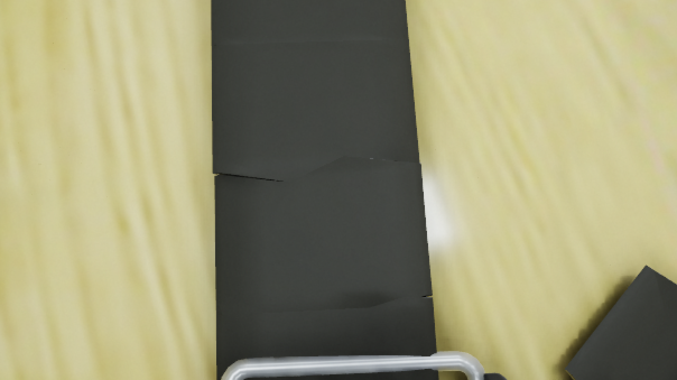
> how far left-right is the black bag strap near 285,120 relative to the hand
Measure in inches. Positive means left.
+0.5
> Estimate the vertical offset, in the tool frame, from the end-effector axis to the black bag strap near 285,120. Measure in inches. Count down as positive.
-1.6
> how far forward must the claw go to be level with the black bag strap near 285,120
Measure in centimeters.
2.8
